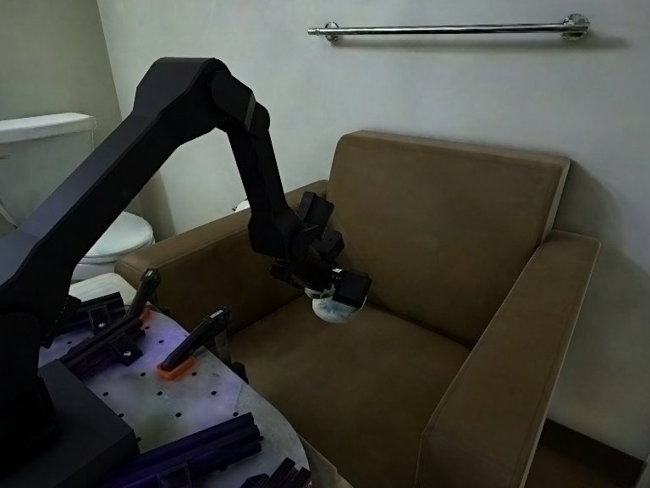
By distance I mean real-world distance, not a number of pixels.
pixel x=160, y=54 / pixel x=633, y=41 distance ... 1593 millimeters.
closest to lens, pixel x=160, y=54 or pixel x=500, y=2 ... Pixel x=500, y=2.
camera depth of pixel x=261, y=374 ... 825 millimeters.
distance from pixel x=261, y=374 to pixel x=500, y=2 ... 956 millimeters.
spatial distance pixel x=322, y=191 to pixel x=172, y=429 ... 867 millimeters.
